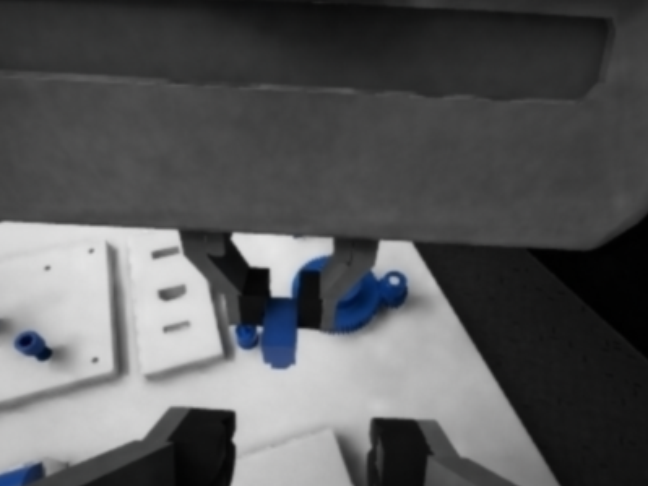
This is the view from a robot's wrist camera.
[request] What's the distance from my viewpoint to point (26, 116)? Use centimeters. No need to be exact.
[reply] Its depth is about 9 centimeters.
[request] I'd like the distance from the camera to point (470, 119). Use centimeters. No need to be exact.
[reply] The depth is 9 centimeters.
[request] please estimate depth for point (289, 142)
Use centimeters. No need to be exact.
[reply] Depth: 10 centimeters.
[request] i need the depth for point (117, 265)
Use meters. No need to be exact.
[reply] It's about 0.28 meters away.
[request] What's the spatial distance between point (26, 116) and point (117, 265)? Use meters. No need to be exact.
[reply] My estimate is 0.21 meters.
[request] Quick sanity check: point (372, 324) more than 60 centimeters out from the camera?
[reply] No
